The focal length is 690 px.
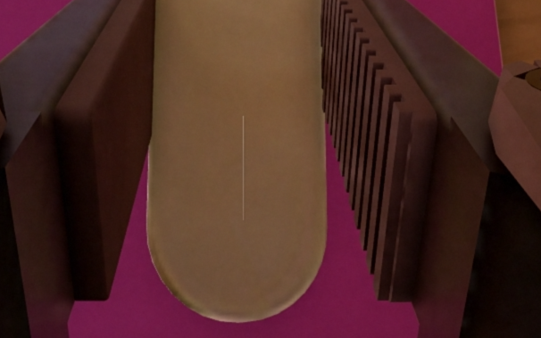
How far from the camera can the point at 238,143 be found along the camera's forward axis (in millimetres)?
100

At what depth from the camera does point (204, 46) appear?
10.0 centimetres

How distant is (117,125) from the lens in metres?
0.067

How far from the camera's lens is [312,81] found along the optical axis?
0.107m

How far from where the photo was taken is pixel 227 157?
0.099 metres

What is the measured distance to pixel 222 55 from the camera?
0.332 ft

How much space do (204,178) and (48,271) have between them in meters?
0.045

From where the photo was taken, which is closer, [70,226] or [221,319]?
[70,226]

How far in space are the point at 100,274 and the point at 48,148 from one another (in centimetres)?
1.4

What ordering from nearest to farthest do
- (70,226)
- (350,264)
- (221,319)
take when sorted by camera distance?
(70,226), (221,319), (350,264)

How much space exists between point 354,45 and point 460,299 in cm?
3.7

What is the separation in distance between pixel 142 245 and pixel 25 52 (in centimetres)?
9.9

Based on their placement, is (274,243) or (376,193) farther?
(274,243)

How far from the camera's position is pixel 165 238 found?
9.4 centimetres

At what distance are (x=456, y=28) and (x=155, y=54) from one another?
0.106 metres

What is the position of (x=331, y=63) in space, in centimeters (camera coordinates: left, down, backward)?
(-0.9, -1.5, -9.7)

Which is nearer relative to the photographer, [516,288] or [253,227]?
[516,288]

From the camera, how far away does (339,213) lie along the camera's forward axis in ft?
0.537

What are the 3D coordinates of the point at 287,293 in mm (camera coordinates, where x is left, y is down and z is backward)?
(-2, 18, -100)

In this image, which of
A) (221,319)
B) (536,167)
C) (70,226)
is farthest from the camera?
(221,319)

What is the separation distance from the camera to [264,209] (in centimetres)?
10.0

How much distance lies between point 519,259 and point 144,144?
0.174ft

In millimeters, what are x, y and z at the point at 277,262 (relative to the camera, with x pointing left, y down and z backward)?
(-1, 13, -100)
